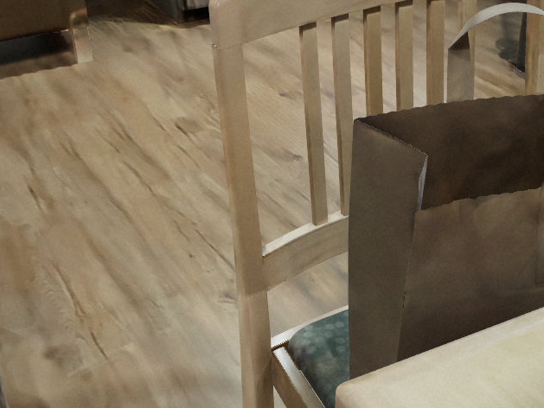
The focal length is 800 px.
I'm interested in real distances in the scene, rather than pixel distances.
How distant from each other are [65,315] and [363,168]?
48.89 inches

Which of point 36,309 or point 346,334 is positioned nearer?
point 346,334

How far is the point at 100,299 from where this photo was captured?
1824mm

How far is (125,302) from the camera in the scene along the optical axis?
1.812 m

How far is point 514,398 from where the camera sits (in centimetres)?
48.4

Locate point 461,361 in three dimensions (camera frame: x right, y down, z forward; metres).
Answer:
(0.120, 0.100, 0.513)

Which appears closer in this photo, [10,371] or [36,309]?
[10,371]

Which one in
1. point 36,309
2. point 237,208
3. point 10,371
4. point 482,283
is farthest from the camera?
point 36,309

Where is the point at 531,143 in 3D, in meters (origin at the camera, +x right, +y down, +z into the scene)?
(0.226, -0.052, 0.722)

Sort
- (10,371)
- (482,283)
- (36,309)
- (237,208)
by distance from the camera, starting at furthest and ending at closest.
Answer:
(36,309)
(10,371)
(237,208)
(482,283)

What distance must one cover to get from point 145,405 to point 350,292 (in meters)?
0.868

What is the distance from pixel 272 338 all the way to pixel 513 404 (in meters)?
0.592

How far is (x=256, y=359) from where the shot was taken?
102.2cm

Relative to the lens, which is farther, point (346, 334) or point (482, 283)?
point (346, 334)

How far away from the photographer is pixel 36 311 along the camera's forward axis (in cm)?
179.0

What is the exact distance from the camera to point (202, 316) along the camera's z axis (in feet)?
5.785

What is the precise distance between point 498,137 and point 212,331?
43.53 inches

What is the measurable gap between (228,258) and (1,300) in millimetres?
549

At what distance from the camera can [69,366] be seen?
1.629 meters

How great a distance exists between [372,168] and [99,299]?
1.262 meters

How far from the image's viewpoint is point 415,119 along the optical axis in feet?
2.280

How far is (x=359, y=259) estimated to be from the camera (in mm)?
749

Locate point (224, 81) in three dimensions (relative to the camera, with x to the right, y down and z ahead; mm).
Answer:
(-53, -134, 891)
